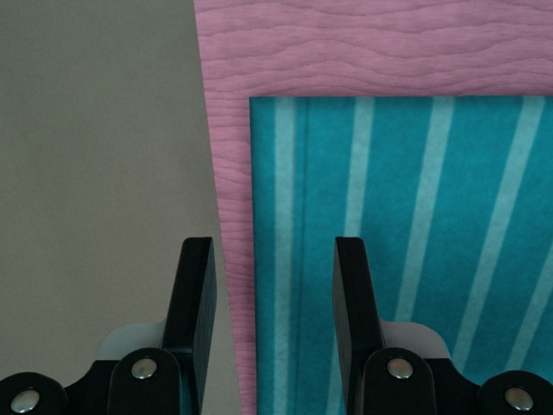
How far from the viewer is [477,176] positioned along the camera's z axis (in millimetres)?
181

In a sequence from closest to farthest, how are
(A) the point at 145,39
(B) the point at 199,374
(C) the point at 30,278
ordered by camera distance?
(B) the point at 199,374
(A) the point at 145,39
(C) the point at 30,278

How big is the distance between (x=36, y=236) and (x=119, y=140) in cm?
9.0

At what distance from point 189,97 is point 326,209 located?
0.387 feet

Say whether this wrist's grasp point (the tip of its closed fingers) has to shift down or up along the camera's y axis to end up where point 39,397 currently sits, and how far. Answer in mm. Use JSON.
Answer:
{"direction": "down", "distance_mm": 17}

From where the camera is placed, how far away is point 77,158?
0.29 meters

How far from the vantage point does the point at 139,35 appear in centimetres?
25.1

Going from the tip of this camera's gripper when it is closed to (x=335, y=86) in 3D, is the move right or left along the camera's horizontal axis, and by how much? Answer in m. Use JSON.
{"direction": "right", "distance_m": 0.020}

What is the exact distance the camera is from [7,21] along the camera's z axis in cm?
24.7

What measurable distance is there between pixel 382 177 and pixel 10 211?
233 mm

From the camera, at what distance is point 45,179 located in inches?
11.59

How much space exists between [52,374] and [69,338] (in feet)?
0.14

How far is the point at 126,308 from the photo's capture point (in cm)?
35.0

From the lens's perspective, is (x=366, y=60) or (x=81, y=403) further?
(x=366, y=60)

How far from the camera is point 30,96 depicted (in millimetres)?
268

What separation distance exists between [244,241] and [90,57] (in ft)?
0.43

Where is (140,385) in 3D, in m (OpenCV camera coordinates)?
(-0.023, 0.030, 0.086)

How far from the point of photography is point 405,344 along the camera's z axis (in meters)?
0.10

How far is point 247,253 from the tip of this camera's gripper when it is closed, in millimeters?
72

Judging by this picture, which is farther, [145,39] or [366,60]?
[145,39]

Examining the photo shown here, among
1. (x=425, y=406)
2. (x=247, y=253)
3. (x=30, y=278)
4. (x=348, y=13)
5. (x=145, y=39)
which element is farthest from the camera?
(x=30, y=278)

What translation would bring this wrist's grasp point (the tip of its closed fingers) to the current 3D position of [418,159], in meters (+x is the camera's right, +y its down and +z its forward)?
(0.050, -0.031, 0.043)

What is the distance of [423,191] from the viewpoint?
0.18 meters

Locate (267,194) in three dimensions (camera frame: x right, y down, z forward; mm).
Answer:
(-3, -5, 184)

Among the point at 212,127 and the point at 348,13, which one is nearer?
the point at 348,13

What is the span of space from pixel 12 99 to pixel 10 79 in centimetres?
1.1

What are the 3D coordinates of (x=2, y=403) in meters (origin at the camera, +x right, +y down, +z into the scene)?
(-0.045, 0.032, 0.084)
